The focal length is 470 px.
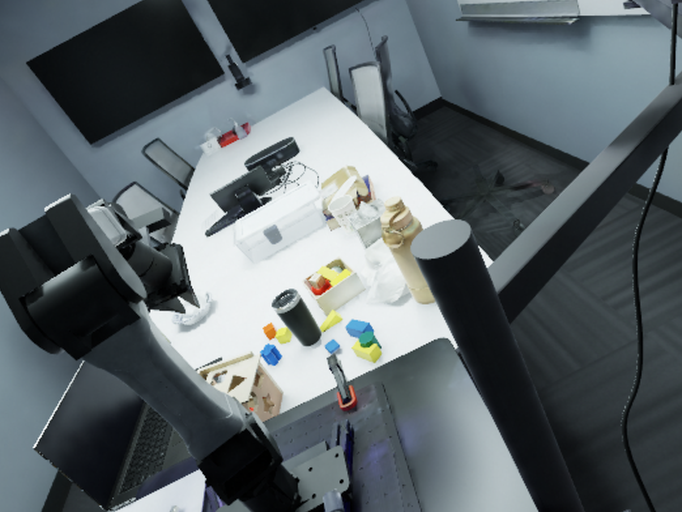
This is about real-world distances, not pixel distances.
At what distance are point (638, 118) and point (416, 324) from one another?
77.6cm

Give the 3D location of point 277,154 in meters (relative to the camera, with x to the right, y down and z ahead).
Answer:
(-0.354, -0.573, 2.619)

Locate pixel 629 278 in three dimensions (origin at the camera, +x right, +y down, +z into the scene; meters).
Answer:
(1.120, 0.088, 1.757)

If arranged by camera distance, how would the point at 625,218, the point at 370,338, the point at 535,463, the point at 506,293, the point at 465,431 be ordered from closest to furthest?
the point at 506,293 < the point at 535,463 < the point at 465,431 < the point at 370,338 < the point at 625,218

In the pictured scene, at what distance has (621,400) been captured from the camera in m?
1.416

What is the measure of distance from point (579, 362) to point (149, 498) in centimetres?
138.0

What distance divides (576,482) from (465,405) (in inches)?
35.46

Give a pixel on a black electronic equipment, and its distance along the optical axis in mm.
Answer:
[239, 191], 2106 mm

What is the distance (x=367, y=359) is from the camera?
3.412 ft

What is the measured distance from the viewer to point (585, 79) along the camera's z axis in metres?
2.014

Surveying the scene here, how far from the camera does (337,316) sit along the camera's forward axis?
1199mm

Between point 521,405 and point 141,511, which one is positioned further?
point 141,511

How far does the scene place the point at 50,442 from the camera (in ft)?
3.200

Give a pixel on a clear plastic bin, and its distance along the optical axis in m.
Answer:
(286,235), 1.703 m

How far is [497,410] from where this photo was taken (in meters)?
0.288

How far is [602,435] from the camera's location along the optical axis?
4.475 feet

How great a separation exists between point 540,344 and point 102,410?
1.426m

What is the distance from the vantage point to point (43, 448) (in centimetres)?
95.6

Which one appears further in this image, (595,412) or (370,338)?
(595,412)
